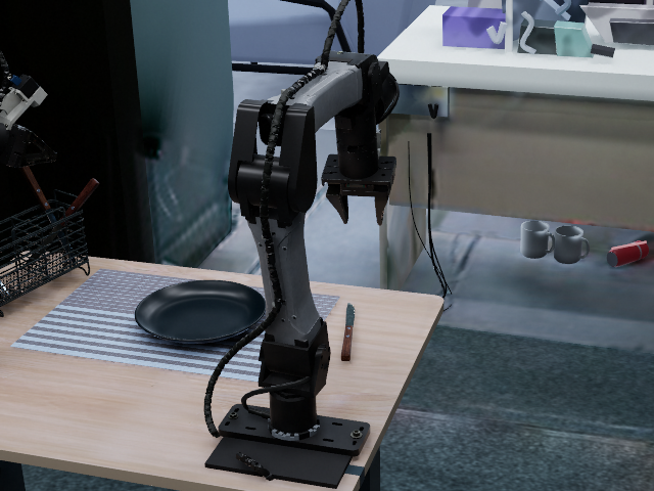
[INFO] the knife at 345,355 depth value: 1.77 m.
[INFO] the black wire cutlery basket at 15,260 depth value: 1.93 m.
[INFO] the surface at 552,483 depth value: 2.60 m.
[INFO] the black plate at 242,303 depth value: 1.93 m.
